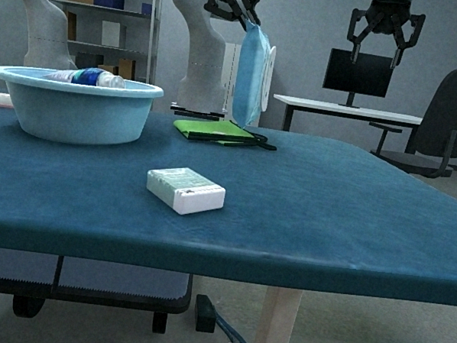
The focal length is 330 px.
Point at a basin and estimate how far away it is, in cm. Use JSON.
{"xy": [46, 100], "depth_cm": 45.3}
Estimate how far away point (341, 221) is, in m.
0.37
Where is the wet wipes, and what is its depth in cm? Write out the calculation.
Position in the image: (250, 88)
Edge pixels: (246, 125), (261, 30)
Size in pixels = sqrt((261 - 246)^2 + (125 - 30)^2) = 96 px
Actual size: about 16.7 cm
Depth = focal length * actual size / size in pixels = 330 * 16.7 / 96 = 57.4 cm
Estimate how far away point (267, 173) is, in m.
0.51
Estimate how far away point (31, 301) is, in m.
1.08
